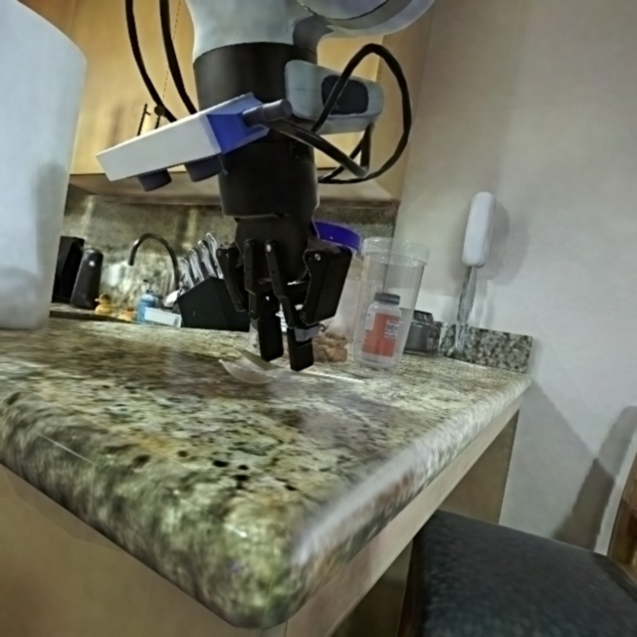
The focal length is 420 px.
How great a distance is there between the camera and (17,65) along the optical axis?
362mm

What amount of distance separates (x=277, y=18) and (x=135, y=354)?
278 millimetres

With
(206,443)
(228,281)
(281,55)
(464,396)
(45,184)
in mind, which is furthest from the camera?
(464,396)

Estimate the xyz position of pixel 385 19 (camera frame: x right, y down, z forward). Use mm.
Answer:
(40, -179, 251)

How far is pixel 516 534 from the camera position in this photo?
0.895m

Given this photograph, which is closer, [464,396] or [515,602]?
[464,396]

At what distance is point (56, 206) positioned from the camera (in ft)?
1.367

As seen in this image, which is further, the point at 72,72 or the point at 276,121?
the point at 72,72

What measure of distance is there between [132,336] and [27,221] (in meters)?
0.156

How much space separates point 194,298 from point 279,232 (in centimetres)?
67.0

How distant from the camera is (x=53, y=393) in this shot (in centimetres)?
21.4

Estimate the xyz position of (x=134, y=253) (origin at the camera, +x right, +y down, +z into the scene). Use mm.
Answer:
(-701, -249, 1605)

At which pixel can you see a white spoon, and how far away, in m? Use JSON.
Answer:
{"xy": [245, 371], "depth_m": 0.312}

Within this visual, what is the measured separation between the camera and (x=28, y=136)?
37.7cm

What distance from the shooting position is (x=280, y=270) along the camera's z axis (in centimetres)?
31.3

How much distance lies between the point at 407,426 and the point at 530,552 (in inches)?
29.01

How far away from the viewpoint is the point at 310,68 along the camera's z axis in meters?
0.270

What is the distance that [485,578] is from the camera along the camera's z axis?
712 millimetres
